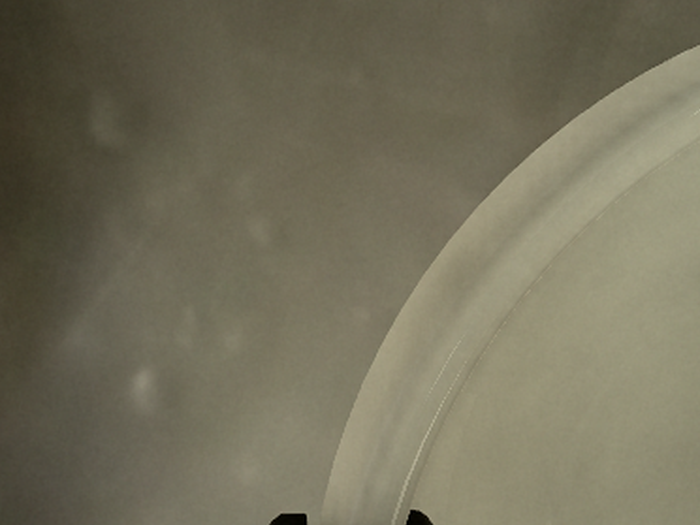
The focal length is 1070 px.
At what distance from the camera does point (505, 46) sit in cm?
22.2

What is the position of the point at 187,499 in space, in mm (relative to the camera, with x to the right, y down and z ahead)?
(-35, 51, 230)

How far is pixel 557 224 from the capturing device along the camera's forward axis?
89 mm

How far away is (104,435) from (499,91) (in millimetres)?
109

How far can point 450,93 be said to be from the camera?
0.223m

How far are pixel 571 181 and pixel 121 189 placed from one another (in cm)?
14.3

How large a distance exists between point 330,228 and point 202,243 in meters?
0.027

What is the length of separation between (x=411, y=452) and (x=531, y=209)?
0.89 inches

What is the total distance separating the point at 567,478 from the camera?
0.456ft

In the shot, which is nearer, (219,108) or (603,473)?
(603,473)

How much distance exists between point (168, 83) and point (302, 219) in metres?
0.038

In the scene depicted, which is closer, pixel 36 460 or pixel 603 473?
pixel 603 473

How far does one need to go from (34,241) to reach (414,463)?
0.473 ft

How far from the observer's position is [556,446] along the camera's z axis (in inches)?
5.40

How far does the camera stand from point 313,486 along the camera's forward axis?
234 millimetres

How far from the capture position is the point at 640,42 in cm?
22.7

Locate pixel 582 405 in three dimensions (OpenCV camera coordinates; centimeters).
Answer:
(3.0, 1.8, 13.7)

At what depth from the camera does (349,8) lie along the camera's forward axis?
21.6 centimetres

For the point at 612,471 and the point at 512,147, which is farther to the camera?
the point at 512,147

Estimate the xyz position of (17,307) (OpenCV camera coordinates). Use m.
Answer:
(-0.067, 0.009, 0.217)

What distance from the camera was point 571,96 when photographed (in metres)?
0.226
